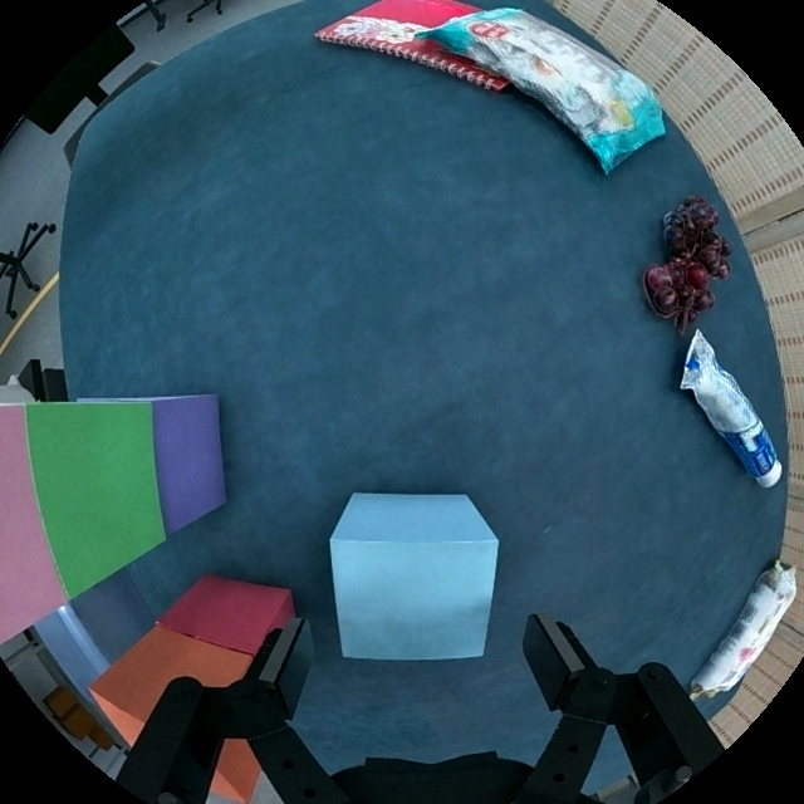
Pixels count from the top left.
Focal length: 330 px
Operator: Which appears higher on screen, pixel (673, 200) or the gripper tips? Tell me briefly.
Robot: Pixel (673, 200) is higher in the image.
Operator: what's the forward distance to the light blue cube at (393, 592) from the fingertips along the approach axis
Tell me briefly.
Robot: Approximately 0.017 meters.
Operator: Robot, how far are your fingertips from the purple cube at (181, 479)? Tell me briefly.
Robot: Estimated at 0.141 meters.
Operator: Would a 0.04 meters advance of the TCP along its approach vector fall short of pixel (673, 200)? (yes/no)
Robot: yes
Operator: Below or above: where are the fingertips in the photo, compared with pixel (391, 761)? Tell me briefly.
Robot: The fingertips appear above pixel (391, 761) in the photo.
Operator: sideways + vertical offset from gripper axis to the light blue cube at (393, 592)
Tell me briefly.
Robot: About 0.010 meters left and 0.009 meters up.
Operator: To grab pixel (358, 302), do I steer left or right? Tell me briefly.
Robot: Left, no doubt.
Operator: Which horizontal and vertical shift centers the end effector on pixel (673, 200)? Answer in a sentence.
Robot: Go 0.246 meters right and 0.277 meters up.
